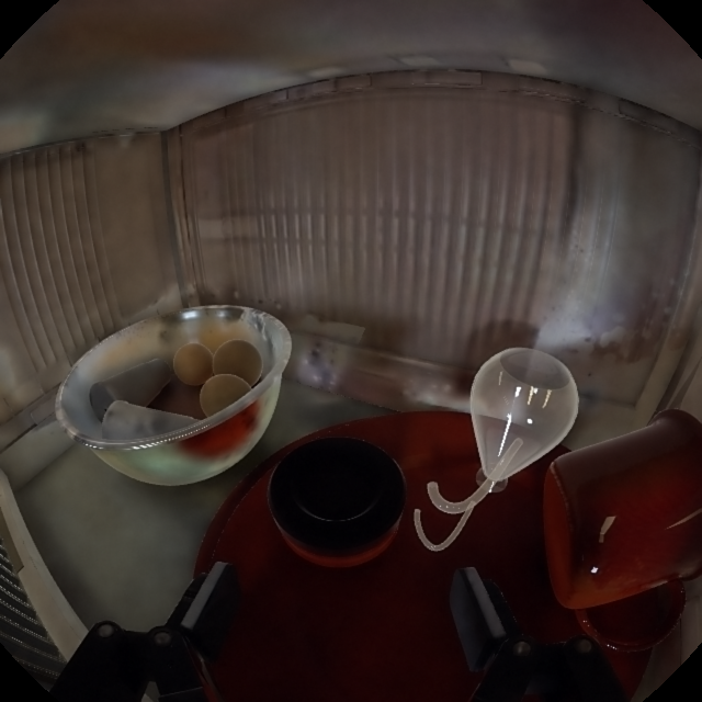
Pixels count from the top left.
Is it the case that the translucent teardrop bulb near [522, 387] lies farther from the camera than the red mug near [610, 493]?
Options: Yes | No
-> Yes
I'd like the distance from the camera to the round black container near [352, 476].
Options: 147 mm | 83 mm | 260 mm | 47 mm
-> 147 mm
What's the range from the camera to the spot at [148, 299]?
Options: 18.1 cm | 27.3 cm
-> 27.3 cm
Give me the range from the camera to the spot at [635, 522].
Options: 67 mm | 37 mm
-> 67 mm
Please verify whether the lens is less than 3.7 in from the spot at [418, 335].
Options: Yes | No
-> No
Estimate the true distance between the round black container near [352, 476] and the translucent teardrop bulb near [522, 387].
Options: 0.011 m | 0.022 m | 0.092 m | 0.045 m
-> 0.092 m
